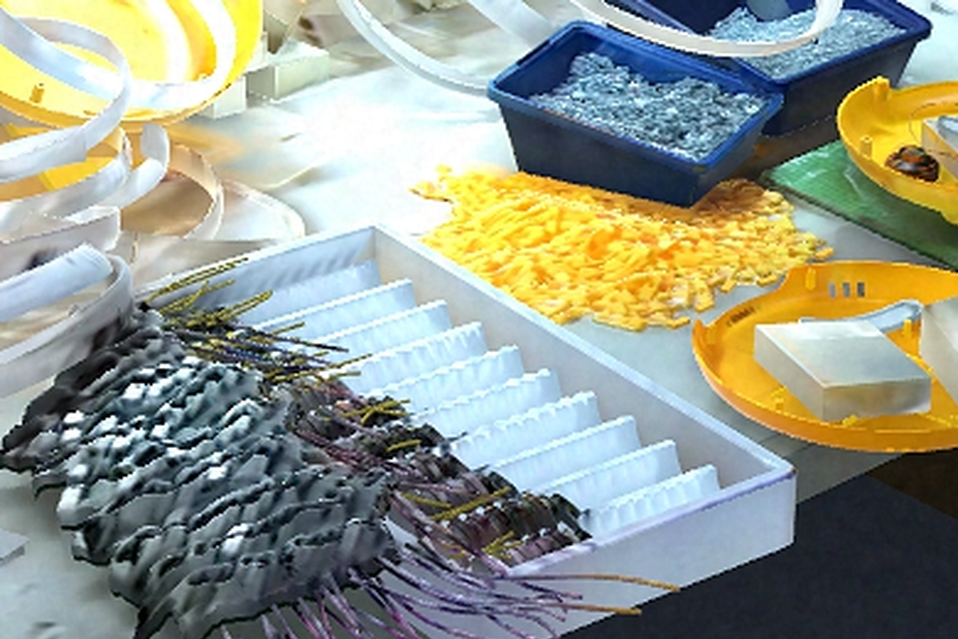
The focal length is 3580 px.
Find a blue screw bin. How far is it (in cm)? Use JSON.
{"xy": [539, 74], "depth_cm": 205.4}
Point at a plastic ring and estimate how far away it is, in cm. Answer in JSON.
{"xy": [703, 47], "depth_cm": 188.3}
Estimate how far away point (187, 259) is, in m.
1.846
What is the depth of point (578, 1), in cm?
188.4
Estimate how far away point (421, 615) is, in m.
1.541
